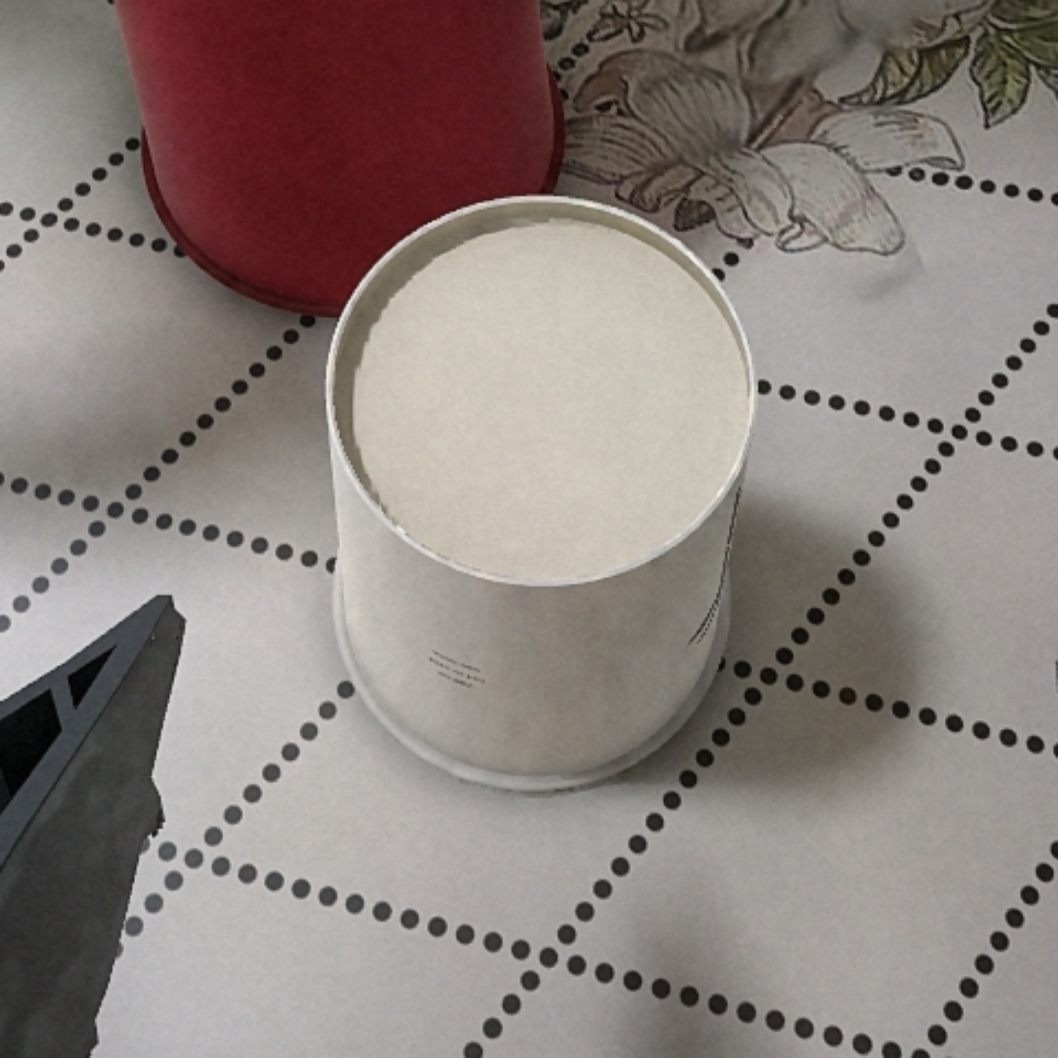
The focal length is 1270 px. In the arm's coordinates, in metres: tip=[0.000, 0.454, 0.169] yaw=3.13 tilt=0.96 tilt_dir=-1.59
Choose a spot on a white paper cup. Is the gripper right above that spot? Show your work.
White paper cup: pixel (494, 452)
Spot straight below the gripper: (569, 808)
Gap right in the image: about -0.012 m
Gap up in the image: about 0.032 m
Image right, in the arm's axes = (cos(yaw), sin(yaw)) = (cos(3.13), sin(3.13)) = (-1.000, 0.012)
Image up, in the arm's axes = (-sin(yaw), cos(yaw)) = (-0.012, -1.000)
Move = gap right * image right + gap up * image up = -0.012 * (-1.000, 0.012) + 0.032 * (-0.012, -1.000) = (0.012, -0.032) m
New position = tip + move = (0.000, 0.454) + (0.012, -0.032) = (0.012, 0.422) m
Distance to move = sqrt(0.012^2 + (-0.032)^2) = 0.034 m
Lined up (within 0.02 m)? 0.034 >= 0.02, so no
